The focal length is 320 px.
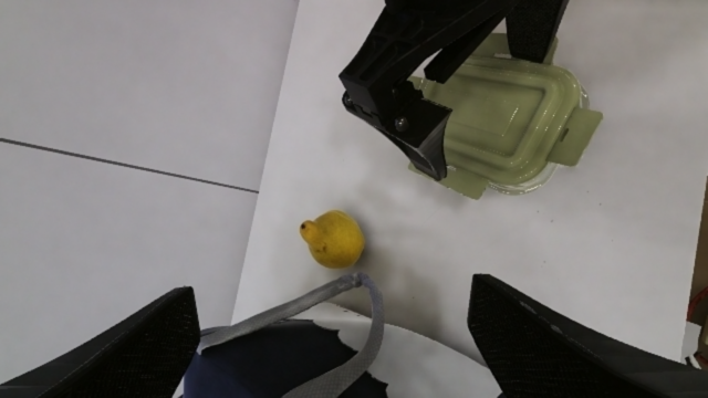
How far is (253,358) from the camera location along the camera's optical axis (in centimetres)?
22.3

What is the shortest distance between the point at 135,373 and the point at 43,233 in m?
0.481

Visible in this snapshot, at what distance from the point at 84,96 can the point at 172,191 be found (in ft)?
0.549

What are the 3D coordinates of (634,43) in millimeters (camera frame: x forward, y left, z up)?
(257, -227, 126)

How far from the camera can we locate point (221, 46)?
54.4 centimetres

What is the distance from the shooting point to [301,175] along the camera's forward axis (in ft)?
1.736

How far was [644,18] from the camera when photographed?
0.839 ft

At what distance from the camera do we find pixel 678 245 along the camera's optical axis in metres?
0.223

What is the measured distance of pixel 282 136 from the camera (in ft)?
1.932

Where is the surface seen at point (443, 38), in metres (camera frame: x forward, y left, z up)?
(0.125, -0.035, 0.063)

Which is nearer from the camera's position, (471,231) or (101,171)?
(471,231)

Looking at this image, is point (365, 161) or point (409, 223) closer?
point (409, 223)

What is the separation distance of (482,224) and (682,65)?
18.8 centimetres

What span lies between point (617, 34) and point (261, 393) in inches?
15.04

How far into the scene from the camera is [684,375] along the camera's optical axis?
0.058 metres

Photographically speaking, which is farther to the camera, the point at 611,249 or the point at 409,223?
the point at 409,223

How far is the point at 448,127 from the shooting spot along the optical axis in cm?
29.0
